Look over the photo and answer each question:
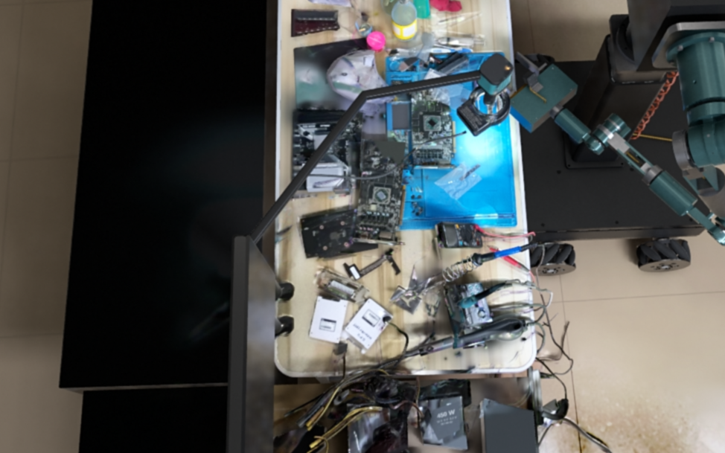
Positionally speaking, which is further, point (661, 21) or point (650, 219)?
point (650, 219)

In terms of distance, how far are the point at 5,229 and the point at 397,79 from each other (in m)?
1.496

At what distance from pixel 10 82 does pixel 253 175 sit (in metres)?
1.354

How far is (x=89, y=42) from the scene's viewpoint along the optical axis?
2.294 meters

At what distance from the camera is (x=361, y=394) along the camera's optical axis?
1.976 metres

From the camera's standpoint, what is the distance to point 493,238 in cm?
204.8

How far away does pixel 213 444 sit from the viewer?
6.596ft

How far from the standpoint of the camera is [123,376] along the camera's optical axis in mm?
2043

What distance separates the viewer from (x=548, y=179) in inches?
102.05

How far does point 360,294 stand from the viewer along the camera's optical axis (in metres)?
2.033

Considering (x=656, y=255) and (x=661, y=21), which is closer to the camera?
(x=661, y=21)

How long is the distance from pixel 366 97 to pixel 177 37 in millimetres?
764

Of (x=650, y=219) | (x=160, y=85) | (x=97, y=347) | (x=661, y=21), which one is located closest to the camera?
(x=661, y=21)

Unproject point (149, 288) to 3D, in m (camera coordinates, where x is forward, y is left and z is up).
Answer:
(2.099, 0.500, -0.145)

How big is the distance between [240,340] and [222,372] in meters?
0.655

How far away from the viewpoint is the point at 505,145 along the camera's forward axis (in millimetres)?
2120

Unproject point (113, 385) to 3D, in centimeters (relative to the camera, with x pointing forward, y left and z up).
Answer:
(204.1, 56.8, -36.3)

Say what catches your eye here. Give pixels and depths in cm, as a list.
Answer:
- teal black instrument (496, 78): 175.5 cm
- dark grey power supply (506, 444): 189.2 cm
